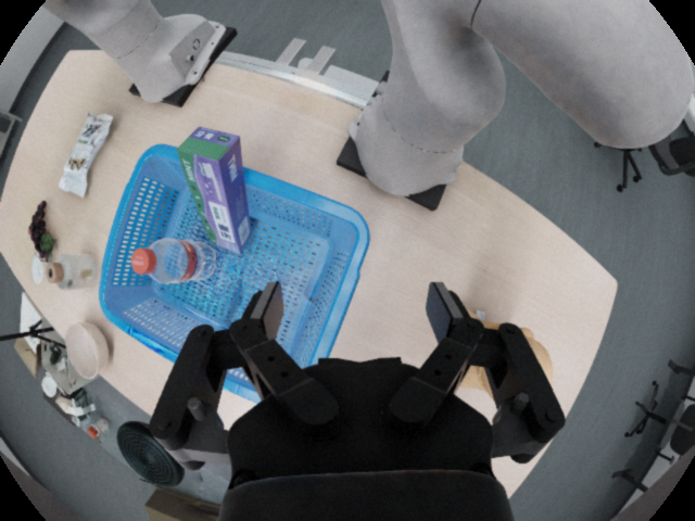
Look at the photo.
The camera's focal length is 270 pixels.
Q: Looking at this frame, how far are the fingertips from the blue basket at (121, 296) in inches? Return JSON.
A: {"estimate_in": 15.7}
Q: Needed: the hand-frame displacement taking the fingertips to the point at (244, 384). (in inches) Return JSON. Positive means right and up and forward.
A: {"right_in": -5.3, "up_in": -7.4, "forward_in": 2.9}
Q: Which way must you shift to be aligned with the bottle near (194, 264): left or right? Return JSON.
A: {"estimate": "left"}
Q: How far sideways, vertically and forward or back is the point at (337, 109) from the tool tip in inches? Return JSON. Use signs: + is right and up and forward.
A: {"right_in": -0.9, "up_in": 5.5, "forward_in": 13.7}
